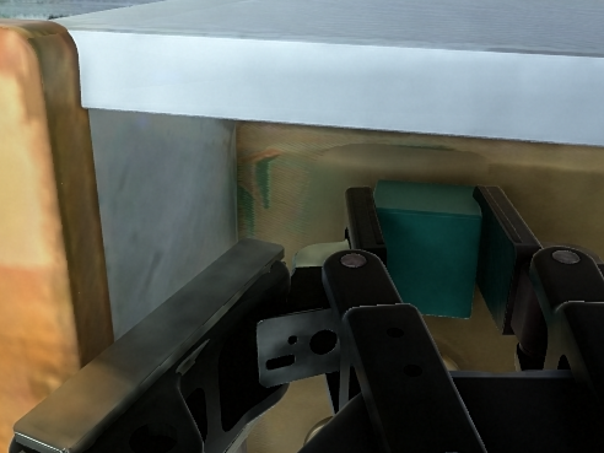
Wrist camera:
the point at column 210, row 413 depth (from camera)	11 cm.
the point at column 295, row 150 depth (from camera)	18 cm.
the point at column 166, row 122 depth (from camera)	14 cm.
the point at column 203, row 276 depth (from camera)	11 cm.
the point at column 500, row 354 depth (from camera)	19 cm.
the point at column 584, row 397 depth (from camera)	9 cm.
